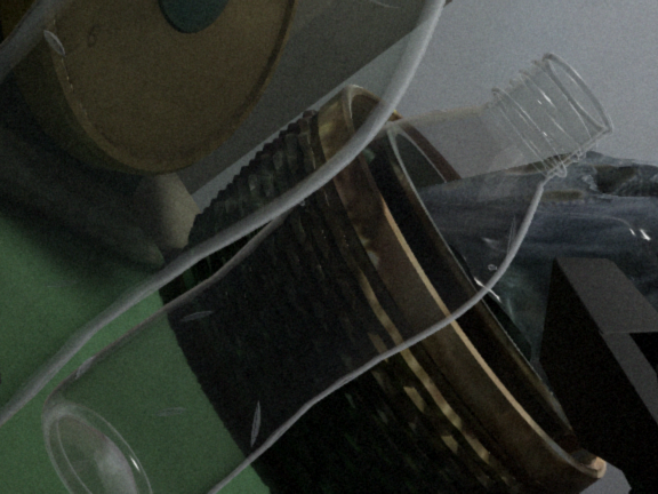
1. What two moves in the plane at right angles to the fingers would put the TCP in line with point [339, 473]? A rough figure will do. Write numbers in words.
Right: three centimetres, down: twenty-four centimetres.
2. How far ahead of the fingertips, in the direction they point, is the clear plastic bottle at [329, 271]? A rough figure will do. Write numbers in words.
Sixteen centimetres.
3. With 70 centimetres more along my pointing direction, would I still be short of point [399, 363]? Answer yes or no.
No.
